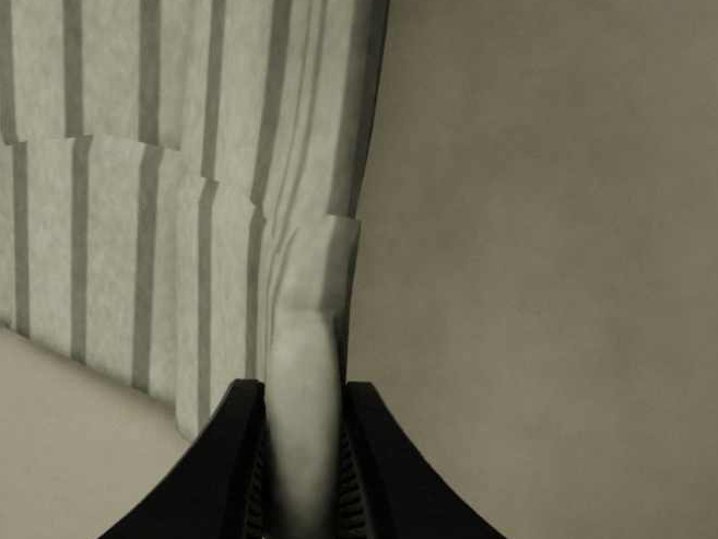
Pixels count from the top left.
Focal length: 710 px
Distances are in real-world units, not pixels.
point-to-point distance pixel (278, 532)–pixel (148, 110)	12 centimeters
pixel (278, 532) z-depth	11 centimeters
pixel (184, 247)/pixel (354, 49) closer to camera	pixel (354, 49)
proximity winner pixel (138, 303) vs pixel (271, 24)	pixel (271, 24)
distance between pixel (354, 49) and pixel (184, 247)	7 centimeters
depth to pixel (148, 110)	18 centimeters
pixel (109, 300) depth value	20 centimeters
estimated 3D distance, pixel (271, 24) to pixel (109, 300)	10 centimeters
